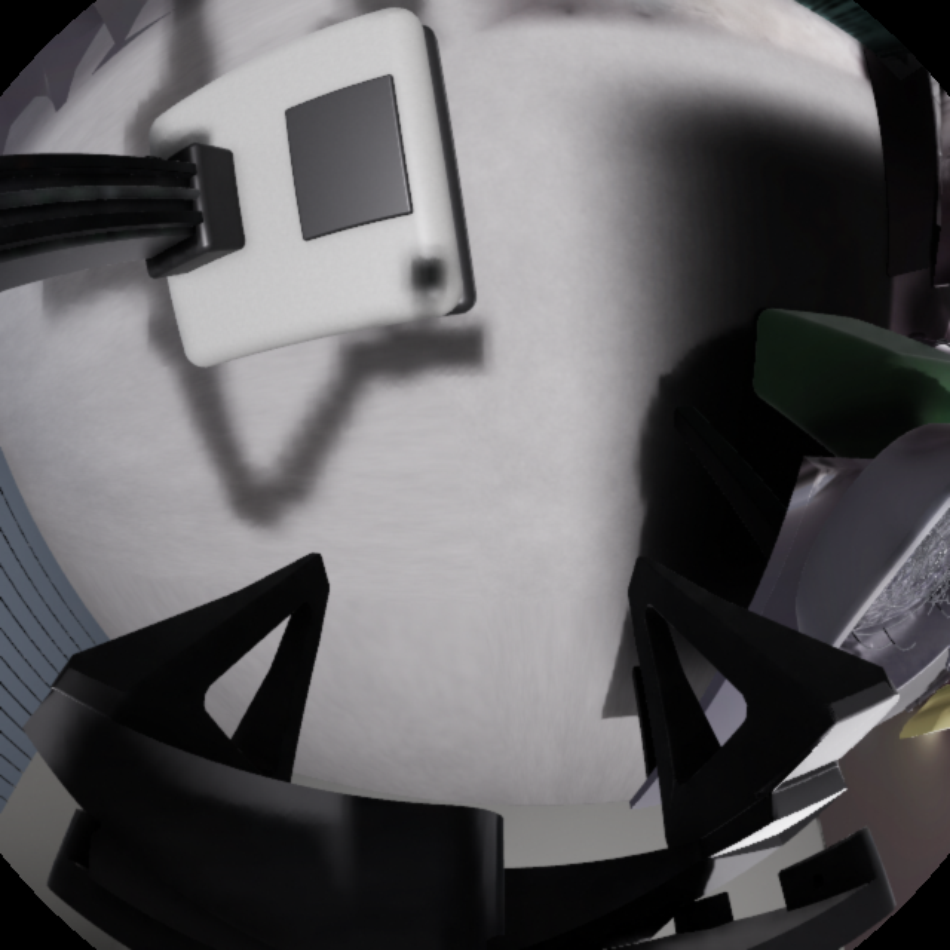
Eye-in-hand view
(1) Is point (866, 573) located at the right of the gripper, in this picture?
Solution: Yes.
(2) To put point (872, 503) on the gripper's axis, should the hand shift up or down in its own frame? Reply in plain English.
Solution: In gripper coordinates, pointing straight at point (872, 503) requires the gripper to move down.
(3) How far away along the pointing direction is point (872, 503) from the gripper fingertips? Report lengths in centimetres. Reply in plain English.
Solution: Counting only the direction the gripper points, point (872, 503) is ahead of the jaw tips by 11.9 cm.
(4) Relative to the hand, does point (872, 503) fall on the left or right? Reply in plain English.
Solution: For alignment with point (872, 503), the direction of travel is right.
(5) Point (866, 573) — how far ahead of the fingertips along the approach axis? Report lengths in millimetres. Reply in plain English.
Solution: Projected onto the approach axis, the distance from the fingertips to point (866, 573) comes to 74 mm.
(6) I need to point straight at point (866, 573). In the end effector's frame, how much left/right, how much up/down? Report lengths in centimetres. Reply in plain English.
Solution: To center point (866, 573) on the tool axis, the gripper moves 29.9 cm right and 9.0 cm down.
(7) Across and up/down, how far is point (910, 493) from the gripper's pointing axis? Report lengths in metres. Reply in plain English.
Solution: In the gripper frame, pointing the fingers straight at point (910, 493) calls for a shift of 0.337 m right and 0.027 m down.
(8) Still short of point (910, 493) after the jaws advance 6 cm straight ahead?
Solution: Yes.
